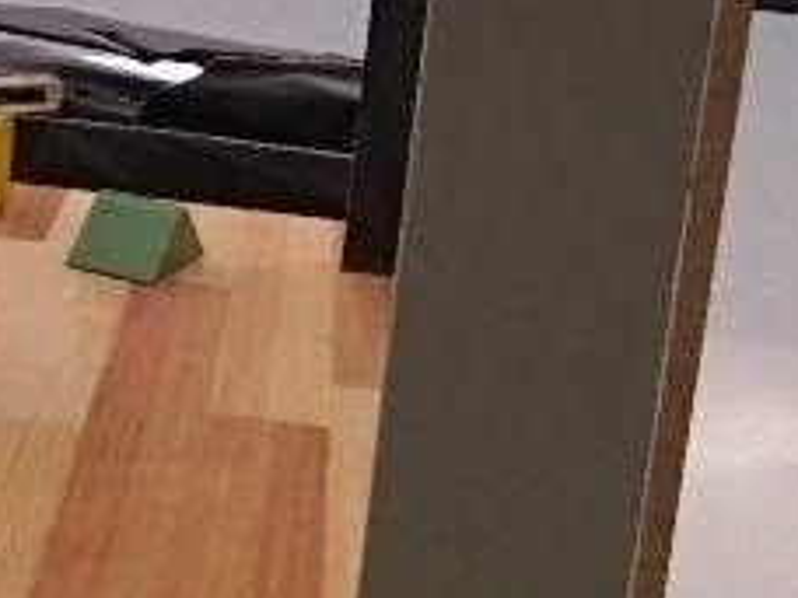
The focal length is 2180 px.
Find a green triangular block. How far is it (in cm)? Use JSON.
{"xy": [141, 243], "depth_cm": 64.9}
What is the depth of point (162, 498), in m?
0.49
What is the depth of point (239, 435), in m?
0.53
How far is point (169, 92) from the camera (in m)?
0.84
